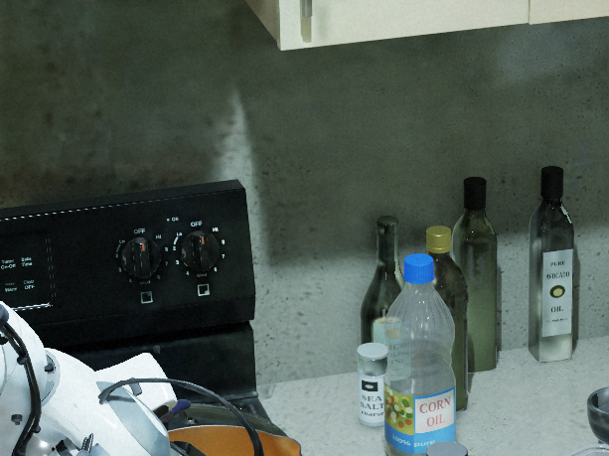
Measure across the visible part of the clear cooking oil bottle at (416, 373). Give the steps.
True size: about 8.6 cm
Edges: (385, 373), (453, 373)
Size in the image = 453 - 385 = 68 px
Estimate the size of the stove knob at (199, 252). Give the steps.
True size: about 5.1 cm
Edges: (199, 230), (199, 271)
Size in the image = 271 - 230 = 41 px
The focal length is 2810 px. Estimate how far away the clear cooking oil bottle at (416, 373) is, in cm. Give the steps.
Depth = focal length * true size / size in the image = 2810 * 8.6 / 68 = 355.4 cm
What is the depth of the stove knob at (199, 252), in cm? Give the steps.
Depth = focal length * true size / size in the image = 2810 * 5.1 / 41 = 349.5 cm
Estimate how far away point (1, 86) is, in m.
3.505
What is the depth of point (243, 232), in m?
3.547
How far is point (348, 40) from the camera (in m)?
3.287
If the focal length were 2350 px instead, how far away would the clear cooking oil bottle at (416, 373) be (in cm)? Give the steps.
Depth = focal length * true size / size in the image = 2350 * 8.6 / 68 = 297.2 cm
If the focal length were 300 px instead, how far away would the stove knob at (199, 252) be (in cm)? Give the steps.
Depth = focal length * true size / size in the image = 300 * 5.1 / 41 = 37.3 cm
